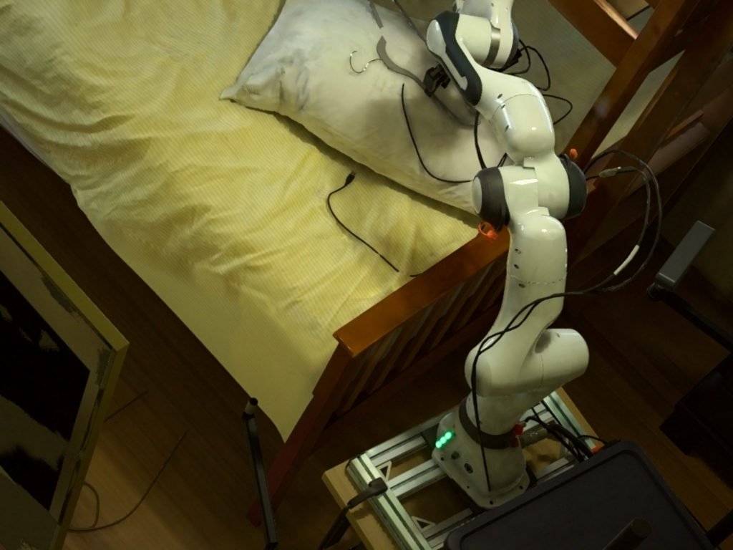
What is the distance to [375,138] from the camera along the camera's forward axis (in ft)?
11.372

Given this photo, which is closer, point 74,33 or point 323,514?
point 74,33

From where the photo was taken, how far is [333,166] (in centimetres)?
353.6

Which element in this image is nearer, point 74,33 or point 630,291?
point 74,33

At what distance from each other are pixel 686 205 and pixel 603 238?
0.825 meters

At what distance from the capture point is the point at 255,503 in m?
3.818

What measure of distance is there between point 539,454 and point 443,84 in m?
0.830

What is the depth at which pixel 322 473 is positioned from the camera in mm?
4017

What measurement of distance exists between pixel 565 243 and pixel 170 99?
3.414ft

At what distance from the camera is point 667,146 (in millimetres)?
3750

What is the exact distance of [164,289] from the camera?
3.587 metres

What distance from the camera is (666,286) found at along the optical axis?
9.787ft

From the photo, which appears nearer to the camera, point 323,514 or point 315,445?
point 315,445

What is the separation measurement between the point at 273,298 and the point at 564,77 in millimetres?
995

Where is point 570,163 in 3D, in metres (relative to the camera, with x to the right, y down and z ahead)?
(0.378, -0.207, 2.936)

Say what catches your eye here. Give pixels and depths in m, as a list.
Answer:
- grey clothes hanger (384, 59): 3.486 m

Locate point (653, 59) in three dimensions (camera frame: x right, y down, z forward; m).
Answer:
(0.552, -0.415, 3.042)

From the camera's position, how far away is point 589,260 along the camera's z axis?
4.233m
